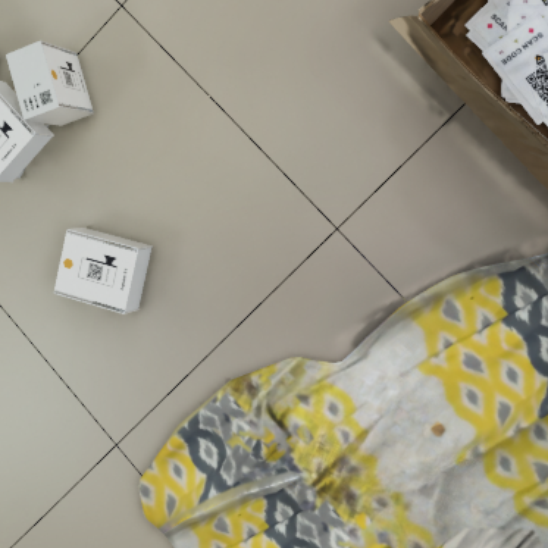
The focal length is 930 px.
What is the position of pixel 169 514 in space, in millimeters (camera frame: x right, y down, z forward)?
(-197, 449, 1763)

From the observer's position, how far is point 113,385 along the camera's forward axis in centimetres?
178.4

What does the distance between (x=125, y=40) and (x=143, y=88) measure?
0.099 metres

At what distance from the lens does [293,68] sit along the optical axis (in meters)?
1.655

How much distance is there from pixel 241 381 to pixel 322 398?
0.485ft

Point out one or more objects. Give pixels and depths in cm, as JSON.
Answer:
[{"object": "box", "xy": [94, 259], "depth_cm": 169.2}]

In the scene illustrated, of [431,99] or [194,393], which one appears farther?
[194,393]

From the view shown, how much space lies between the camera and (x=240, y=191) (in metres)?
1.695

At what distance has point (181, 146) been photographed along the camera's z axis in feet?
5.624

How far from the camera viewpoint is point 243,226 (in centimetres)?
169.9

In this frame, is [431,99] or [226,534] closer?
[431,99]

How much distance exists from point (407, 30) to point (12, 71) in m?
0.694

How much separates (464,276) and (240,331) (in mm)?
408

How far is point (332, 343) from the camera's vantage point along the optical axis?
5.506 feet

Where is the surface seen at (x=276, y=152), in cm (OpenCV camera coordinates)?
(0.5, -21.9, 167.4)

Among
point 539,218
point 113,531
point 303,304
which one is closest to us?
point 539,218

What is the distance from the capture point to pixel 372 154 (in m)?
1.635

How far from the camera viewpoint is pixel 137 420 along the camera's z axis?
1778 millimetres
